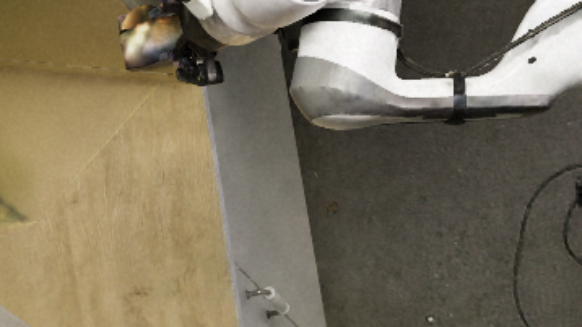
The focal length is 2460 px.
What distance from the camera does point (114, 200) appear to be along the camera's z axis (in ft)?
10.851

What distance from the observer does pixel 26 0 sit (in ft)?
10.117

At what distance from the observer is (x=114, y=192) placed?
3311 millimetres

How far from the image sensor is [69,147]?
3344mm

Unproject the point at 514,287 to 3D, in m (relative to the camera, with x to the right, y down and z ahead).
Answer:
(0.370, 0.204, 4.077)

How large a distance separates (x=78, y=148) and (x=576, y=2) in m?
1.084

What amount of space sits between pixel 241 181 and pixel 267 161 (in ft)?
0.808

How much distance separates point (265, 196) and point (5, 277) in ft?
1.834

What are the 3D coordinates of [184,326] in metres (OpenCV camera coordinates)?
(-0.140, 0.214, 3.235)

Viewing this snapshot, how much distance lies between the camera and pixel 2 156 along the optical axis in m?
3.363

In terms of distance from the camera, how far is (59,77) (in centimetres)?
337.7

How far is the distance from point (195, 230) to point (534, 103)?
0.931 metres

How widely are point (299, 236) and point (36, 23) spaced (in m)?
0.905

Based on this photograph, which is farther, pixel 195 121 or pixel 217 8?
pixel 195 121

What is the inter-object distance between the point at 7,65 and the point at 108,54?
199 millimetres

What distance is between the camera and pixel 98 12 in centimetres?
308.1

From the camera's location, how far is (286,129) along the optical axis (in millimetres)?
4057

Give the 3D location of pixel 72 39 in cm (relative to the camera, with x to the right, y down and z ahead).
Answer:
(-28.6, -16.2, 321.7)

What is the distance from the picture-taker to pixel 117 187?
10.865ft
